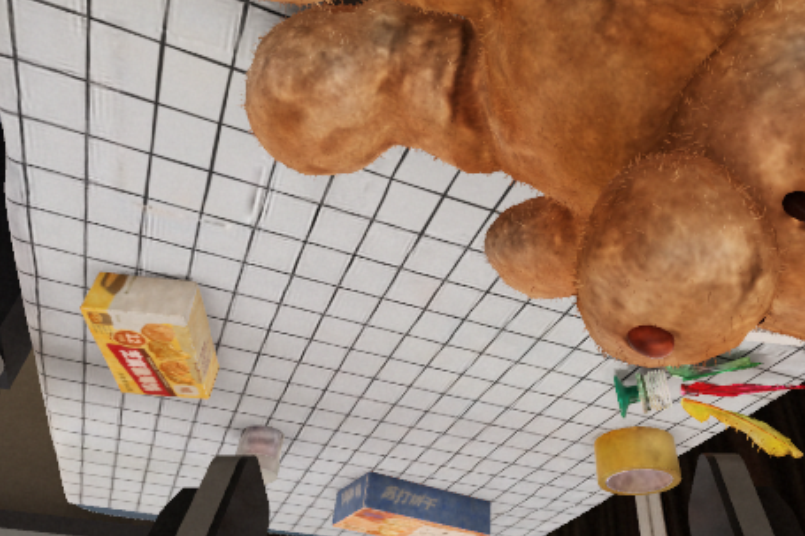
Q1. Is the yellow tape roll at pixel (x=632, y=457)'s width under 6cm? (yes/no)
A1. no

Q2. Which object has the greater depth, the teddy bear at pixel (x=682, y=71) or the yellow snack box at pixel (x=122, y=321)?
A2. the yellow snack box

Q3. Roughly how far is the cup at pixel (x=260, y=437) from the yellow tape roll at pixel (x=632, y=457) in the actual scene, in cm?
A3. 42cm

